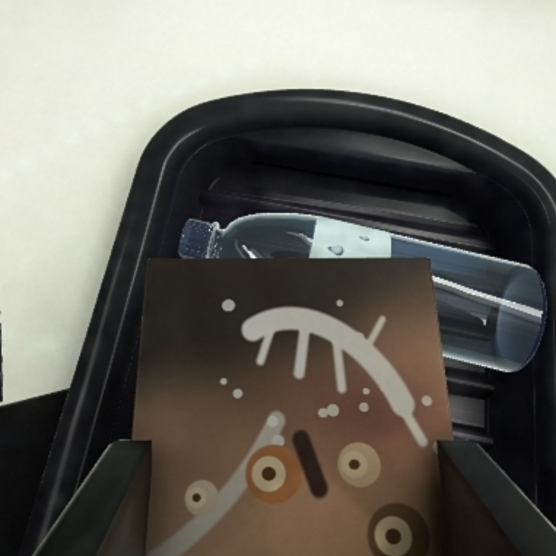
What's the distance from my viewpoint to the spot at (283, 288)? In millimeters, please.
78

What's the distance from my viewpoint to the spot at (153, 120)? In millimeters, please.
193

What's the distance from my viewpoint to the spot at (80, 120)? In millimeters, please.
192

